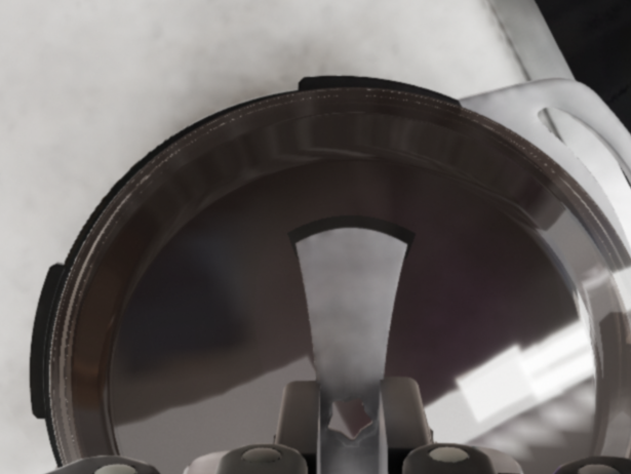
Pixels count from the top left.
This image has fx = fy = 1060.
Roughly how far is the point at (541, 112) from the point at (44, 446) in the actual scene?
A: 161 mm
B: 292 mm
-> A
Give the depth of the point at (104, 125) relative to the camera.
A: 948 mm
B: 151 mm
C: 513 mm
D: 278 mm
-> D
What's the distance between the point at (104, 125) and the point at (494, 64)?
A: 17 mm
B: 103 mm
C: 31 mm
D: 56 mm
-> B
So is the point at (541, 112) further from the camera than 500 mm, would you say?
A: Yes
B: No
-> B
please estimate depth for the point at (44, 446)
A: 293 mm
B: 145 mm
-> A
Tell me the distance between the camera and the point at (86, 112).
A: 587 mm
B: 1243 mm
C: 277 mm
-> C
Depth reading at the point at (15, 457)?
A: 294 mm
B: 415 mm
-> A
